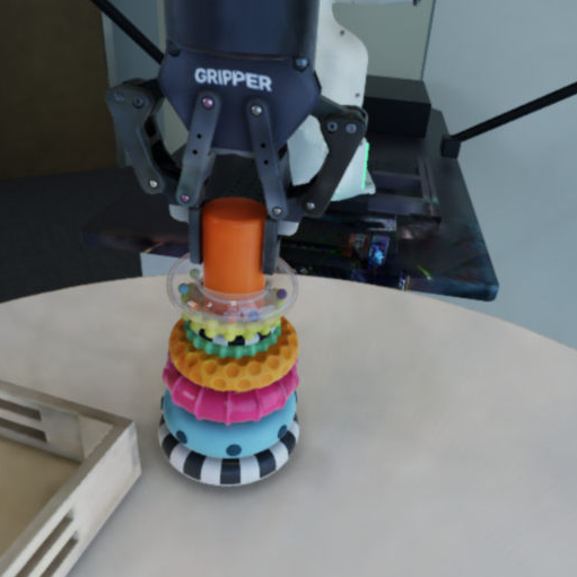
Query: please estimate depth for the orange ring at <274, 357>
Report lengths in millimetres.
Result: roughly 355 mm
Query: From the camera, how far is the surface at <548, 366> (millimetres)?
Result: roughly 528 mm
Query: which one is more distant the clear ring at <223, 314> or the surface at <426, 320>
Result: the surface at <426, 320>
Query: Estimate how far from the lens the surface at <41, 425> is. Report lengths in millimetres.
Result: roughly 391 mm
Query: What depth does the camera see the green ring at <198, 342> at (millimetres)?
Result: roughly 351 mm
